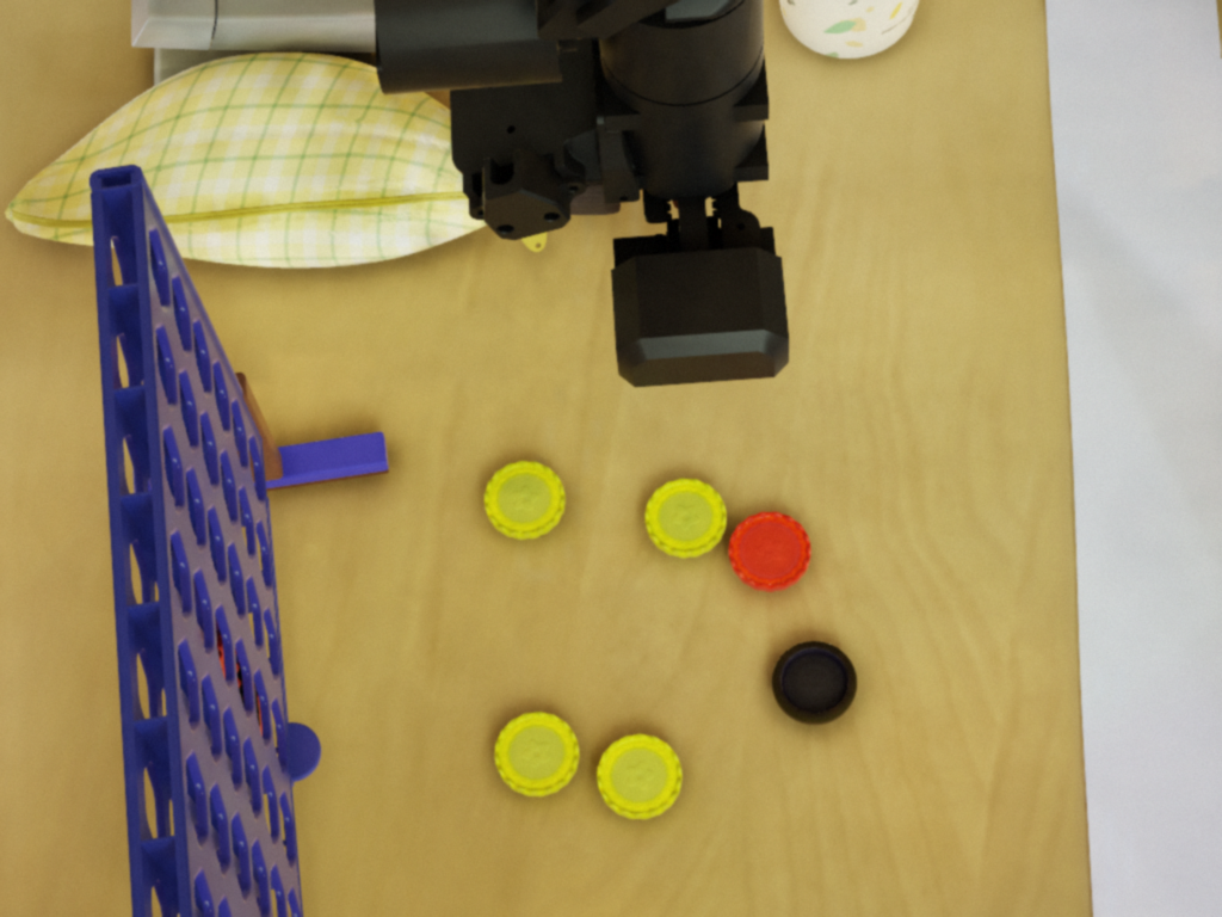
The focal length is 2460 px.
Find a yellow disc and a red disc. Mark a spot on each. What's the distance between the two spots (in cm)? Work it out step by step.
Yellow disc: at (676, 531), depth ~ 96.2 cm
Red disc: at (753, 549), depth ~ 95.7 cm
Difference in the image plane ~ 3.1 cm
Depth difference = 96.2 - 95.7 = 0.5 cm
Distance = sqrt(difference in the image plane**2 + depth difference**2) = sqrt(3.1**2 + 0.5**2) = 3.1 cm
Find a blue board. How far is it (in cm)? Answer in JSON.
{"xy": [197, 571], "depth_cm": 76.3}
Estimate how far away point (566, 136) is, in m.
0.870
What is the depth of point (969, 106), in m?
1.039
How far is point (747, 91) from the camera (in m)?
0.851
